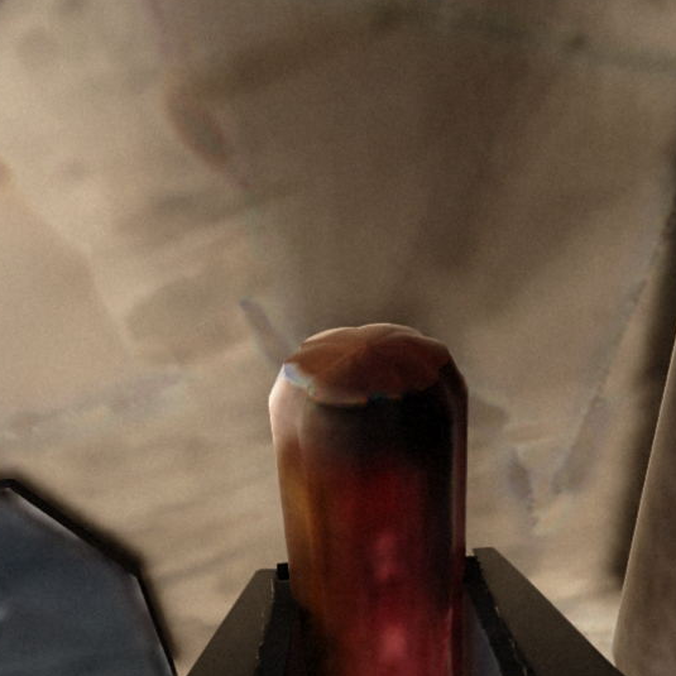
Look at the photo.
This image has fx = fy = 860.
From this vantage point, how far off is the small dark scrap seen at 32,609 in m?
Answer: 0.135
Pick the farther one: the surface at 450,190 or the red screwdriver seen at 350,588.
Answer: surface at 450,190
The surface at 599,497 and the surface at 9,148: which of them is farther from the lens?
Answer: surface at 599,497
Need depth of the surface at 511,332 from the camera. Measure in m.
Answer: 0.118
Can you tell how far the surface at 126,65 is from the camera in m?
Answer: 0.099
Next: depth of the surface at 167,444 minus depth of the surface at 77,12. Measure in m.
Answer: 0.028
